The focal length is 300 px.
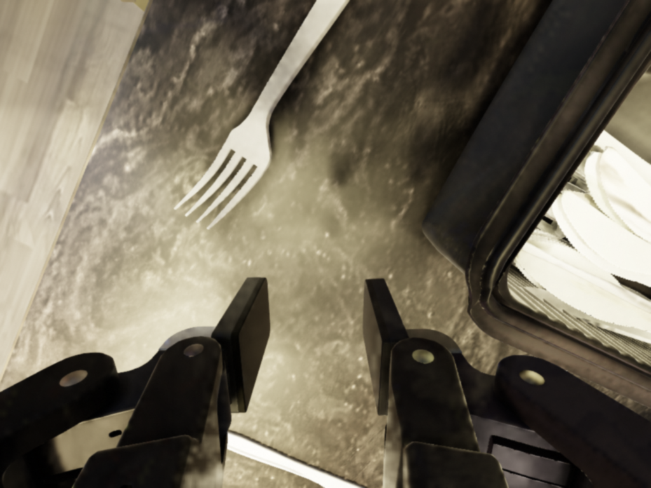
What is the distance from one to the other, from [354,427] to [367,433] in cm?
1.1

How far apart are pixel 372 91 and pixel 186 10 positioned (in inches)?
3.63

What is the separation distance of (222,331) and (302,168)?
0.11m

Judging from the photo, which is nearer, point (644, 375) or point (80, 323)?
point (644, 375)

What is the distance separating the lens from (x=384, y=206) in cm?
16.8

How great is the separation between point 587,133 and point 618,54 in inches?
0.83

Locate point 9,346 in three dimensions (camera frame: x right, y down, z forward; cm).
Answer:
(-117.0, 38.1, 111.7)

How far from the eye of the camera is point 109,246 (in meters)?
0.17

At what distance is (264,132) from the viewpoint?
146 millimetres

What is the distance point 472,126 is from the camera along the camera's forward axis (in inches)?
6.22

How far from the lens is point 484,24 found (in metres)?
0.14

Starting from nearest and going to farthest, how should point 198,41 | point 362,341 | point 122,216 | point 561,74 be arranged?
point 561,74, point 198,41, point 122,216, point 362,341

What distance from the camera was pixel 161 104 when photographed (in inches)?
5.79

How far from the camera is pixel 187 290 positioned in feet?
0.58

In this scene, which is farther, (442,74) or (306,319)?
(306,319)

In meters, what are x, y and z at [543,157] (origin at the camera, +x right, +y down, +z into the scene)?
(0.064, -0.025, 0.088)

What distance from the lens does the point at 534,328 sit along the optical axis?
102 millimetres
